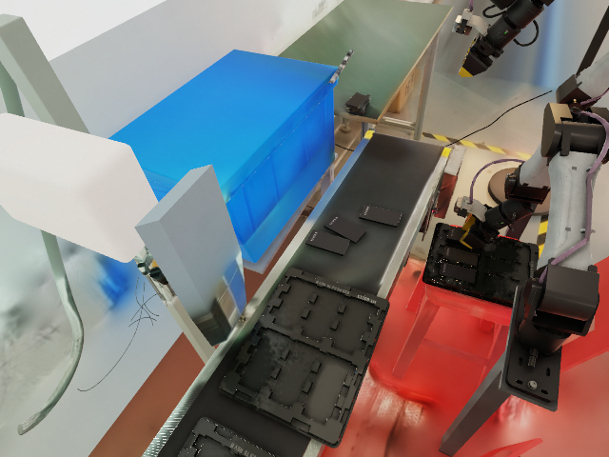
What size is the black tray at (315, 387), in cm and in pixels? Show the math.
Real span ≈ 27.2 cm
Edge pixels: (276, 420), (344, 284)
Apparent span = √((344 − 276)² + (420 − 284)²) = 152 px
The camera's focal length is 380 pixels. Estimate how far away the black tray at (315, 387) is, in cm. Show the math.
Distance = focal length × real span / apparent span = 380 × 27.2 / 152 = 68.0 cm
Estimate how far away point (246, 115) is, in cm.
96.8
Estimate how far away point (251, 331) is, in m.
0.71
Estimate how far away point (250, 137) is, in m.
0.90
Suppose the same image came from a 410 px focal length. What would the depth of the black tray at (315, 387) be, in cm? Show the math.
Distance = focal length × real span / apparent span = 410 × 27.2 / 152 = 73.4 cm
